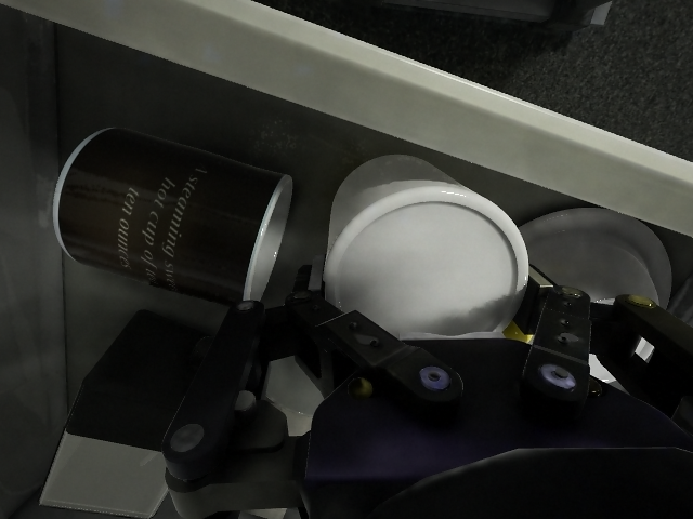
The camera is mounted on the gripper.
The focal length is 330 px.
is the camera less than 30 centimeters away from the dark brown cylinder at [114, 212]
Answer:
yes
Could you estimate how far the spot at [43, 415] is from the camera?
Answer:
30.4 centimeters
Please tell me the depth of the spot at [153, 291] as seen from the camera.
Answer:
26.9 centimeters
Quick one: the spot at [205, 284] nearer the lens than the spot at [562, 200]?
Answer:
yes
